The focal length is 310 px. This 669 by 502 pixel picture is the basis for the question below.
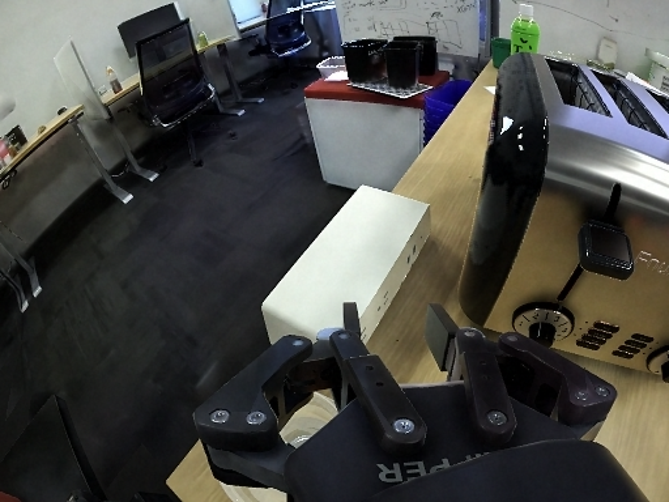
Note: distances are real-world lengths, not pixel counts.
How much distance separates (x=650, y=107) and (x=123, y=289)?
74.76 inches

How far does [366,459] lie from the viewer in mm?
64

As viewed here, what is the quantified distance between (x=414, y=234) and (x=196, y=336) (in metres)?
1.147

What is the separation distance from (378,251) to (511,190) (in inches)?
5.15

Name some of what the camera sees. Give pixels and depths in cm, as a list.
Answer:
- green tea bottle (523, 38): 47.4 cm
- black bin (407, 54): 93.4 cm

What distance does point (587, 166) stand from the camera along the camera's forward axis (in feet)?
0.386

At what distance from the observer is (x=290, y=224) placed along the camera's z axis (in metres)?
1.510

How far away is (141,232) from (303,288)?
188.8cm

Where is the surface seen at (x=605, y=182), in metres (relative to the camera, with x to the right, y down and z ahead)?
(0.136, -0.034, 0.114)

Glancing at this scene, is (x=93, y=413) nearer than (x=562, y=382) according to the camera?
No

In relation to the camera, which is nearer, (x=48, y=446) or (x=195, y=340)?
(x=48, y=446)

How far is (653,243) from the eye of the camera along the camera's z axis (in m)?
0.110

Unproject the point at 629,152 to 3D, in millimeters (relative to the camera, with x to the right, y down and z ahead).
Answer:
(154, -52, 108)

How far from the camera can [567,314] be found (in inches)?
6.88

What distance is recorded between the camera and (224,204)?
1.722 meters

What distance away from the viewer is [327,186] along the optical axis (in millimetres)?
1664

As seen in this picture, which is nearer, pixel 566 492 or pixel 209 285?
pixel 566 492

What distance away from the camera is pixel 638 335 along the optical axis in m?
0.151
